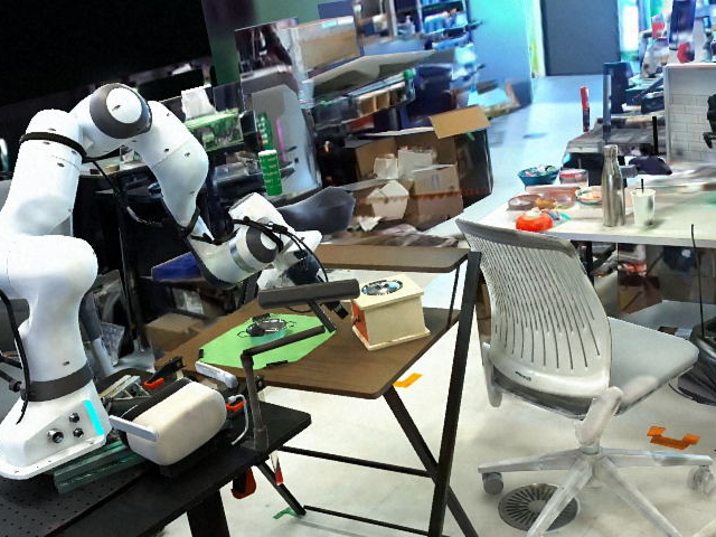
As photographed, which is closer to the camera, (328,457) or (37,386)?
(37,386)

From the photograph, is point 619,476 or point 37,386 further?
point 619,476

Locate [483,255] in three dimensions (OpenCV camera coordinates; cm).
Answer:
(31.4, -3.2, 217.3)

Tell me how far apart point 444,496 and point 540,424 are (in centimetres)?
99.2

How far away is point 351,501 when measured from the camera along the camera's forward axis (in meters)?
2.67

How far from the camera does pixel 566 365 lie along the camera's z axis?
2104 millimetres

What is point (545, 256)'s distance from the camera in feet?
6.46

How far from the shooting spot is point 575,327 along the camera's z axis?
6.742ft

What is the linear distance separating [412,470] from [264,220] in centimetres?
72.8

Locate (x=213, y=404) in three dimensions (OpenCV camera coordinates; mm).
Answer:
(-263, 247, 1582)

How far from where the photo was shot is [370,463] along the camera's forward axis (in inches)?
85.34

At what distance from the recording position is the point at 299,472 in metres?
2.88

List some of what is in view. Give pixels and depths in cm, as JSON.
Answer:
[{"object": "cream box", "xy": [394, 317], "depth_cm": 197.9}, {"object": "silver lid", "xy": [388, 284], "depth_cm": 204.2}, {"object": "light grey chair", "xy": [535, 302], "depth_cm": 210.1}]

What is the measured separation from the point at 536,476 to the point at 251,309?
1.02 metres

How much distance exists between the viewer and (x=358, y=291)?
1.47 metres

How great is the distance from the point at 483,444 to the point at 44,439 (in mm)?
1657

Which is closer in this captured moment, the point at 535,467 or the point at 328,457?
the point at 328,457

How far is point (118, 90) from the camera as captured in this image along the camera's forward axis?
1.60 meters
